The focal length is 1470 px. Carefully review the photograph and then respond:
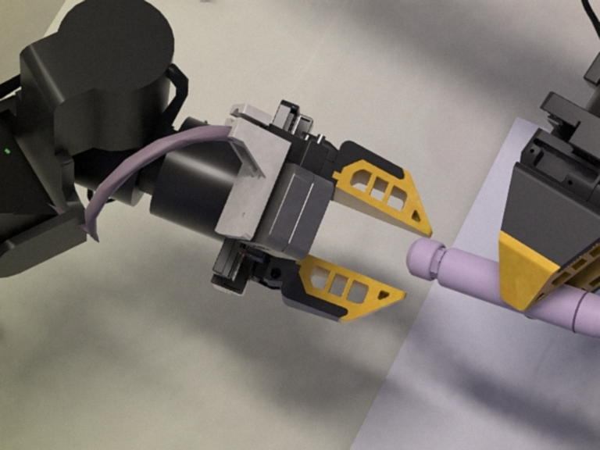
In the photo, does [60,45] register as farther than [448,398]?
No

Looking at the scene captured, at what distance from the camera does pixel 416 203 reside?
78.1cm

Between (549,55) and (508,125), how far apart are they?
0.06 metres

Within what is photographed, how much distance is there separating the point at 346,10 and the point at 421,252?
297mm

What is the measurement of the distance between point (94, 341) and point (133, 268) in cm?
5.4

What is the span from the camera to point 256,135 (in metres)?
0.70

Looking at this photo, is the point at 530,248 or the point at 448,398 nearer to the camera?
the point at 530,248

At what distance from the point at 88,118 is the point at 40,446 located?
300mm

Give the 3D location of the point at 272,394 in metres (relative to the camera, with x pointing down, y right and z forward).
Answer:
(0.108, -0.018, 0.935)

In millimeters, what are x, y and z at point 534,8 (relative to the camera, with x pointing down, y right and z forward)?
(-148, 160, 1003)

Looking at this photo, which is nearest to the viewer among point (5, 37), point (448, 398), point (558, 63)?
point (448, 398)

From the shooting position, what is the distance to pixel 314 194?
700 mm

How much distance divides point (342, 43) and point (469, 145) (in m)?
0.12

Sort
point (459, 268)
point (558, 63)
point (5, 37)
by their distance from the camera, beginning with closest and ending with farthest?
point (459, 268)
point (558, 63)
point (5, 37)

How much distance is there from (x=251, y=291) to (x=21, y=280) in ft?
0.51

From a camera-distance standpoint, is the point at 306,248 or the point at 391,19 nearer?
the point at 306,248

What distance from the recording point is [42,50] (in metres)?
0.70

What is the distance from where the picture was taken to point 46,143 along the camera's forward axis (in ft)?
2.42

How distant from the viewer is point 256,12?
1.02m

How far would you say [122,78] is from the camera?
701mm

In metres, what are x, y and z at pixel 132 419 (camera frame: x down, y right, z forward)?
(0.124, -0.107, 0.939)

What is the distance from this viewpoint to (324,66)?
1004mm

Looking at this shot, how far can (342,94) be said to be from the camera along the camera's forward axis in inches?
39.22
